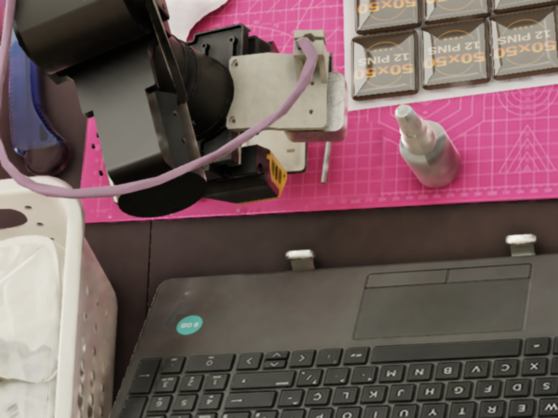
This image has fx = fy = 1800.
**Compute the depth of the bottle nozzle at x=406, y=114 in camera coordinates. Round it. Write numbers in words.**
one hundred nineteen centimetres

**how far away is pixel x=139, y=365 from the camera in this shot
Round it. Write numbers in words.**
one hundred twenty-five centimetres

**What's the distance to the flat square tile at x=383, y=54 from the camera position? Round it. Write numbers in words.**
one hundred thirty-two centimetres

**Range to the glue bottle at x=447, y=167? Round it. Write numbers in words.**
one hundred twenty-six centimetres

